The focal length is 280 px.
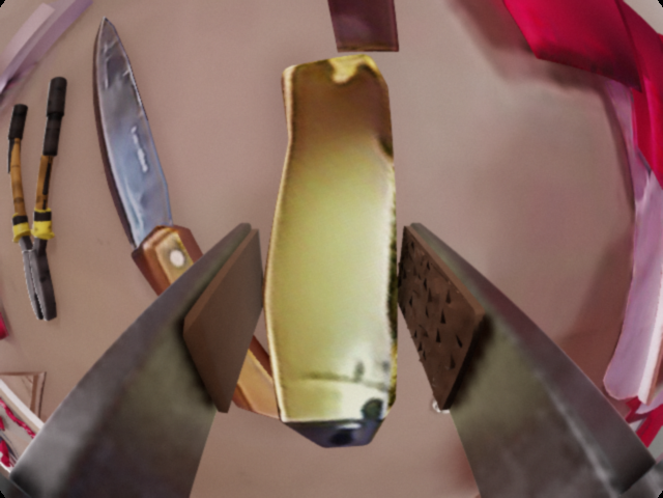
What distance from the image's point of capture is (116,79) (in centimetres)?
10.8

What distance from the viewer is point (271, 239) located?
0.079 meters

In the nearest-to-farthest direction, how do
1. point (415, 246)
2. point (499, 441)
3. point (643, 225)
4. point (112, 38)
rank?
point (499, 441)
point (415, 246)
point (112, 38)
point (643, 225)

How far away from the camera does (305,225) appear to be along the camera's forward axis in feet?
0.255

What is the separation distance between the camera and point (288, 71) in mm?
71

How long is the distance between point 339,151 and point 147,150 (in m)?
0.105

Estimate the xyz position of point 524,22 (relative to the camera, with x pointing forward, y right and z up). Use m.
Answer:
(0.087, 0.099, 0.116)

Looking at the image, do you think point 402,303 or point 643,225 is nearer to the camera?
point 402,303

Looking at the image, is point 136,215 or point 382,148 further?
point 136,215

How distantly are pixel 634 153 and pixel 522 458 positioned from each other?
260mm

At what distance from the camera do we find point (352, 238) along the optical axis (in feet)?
0.257

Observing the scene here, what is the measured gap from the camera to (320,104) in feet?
0.237

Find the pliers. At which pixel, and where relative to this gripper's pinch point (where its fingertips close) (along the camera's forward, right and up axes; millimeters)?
(57,92), offset (12, -176, 105)

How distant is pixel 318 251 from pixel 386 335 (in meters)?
0.034

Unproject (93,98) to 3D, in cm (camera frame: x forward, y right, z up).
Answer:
(10.9, -14.2, 9.0)

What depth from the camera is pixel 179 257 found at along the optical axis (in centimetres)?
11.6

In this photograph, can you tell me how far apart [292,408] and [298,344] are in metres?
0.027

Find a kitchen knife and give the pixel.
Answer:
(143,167)

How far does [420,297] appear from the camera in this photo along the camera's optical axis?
0.067 m
